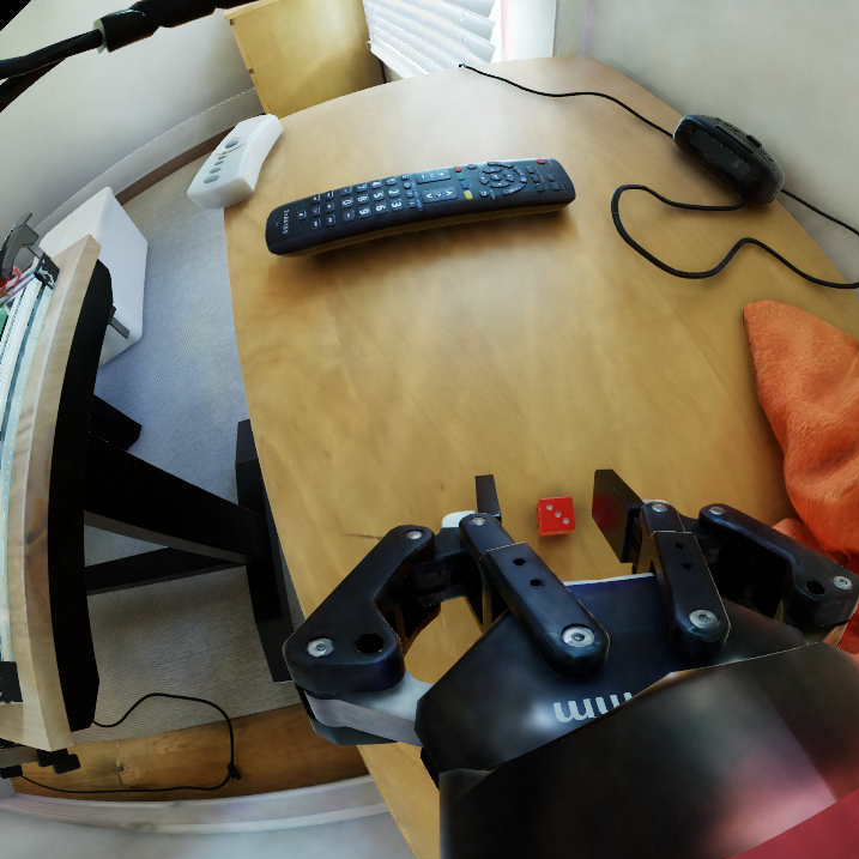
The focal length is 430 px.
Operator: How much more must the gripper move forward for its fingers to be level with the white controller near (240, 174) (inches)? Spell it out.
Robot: Seven inches
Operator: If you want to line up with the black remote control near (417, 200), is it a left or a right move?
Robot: Left
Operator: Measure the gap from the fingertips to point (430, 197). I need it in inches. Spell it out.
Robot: Eight inches
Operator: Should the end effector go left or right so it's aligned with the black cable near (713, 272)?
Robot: Right
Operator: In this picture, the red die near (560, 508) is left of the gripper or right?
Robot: Right
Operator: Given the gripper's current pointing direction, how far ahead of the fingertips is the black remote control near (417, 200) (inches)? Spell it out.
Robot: Five inches
